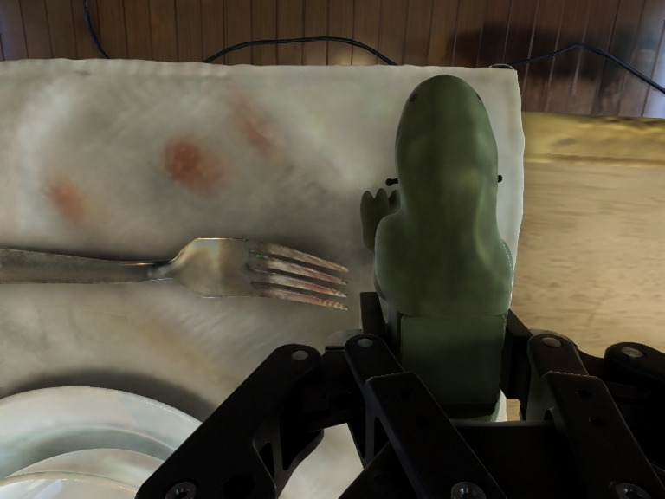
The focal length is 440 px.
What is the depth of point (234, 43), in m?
0.99
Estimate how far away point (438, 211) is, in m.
0.12
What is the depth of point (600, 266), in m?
0.19
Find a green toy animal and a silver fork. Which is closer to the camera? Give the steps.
Green toy animal: at (461, 317), depth ~ 12.6 cm
Silver fork: at (228, 271), depth ~ 18.7 cm
Compare the depths: 12.6 < 18.7
Closer to the camera: green toy animal
